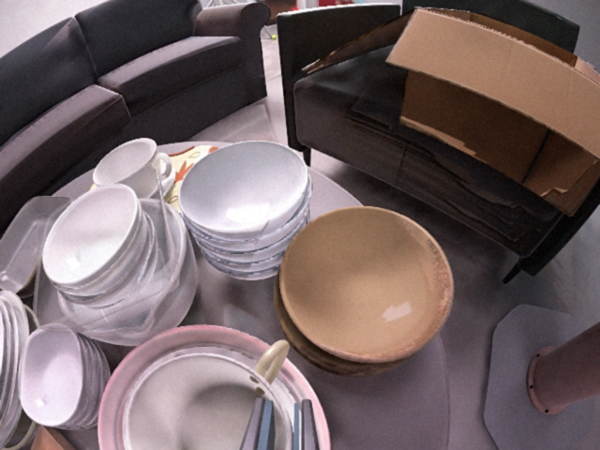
> Give me the difference in range between the cardboard box seen at (498, 75) and the small dish seen at (43, 391), the first being farther. Measure in cm.
approx. 10.9 cm
> For this image, is the tan bowl seen at (382, 289) less than 11 cm away from the camera?
no
> So which is further, pixel (401, 177) or pixel (80, 249)?
pixel (401, 177)
> Which is at a greater distance from the camera, pixel (379, 359) or pixel (487, 405)?
pixel (487, 405)
